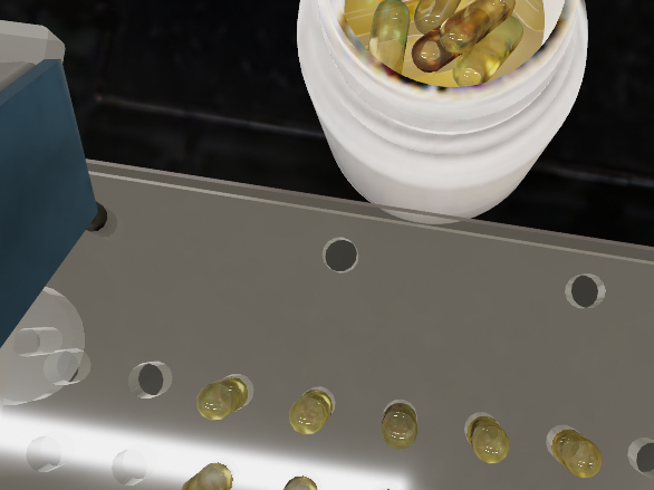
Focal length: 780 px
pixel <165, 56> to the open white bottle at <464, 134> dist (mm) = 94
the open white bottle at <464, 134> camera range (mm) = 121
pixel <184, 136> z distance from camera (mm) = 186
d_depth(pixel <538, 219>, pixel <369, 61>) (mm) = 71
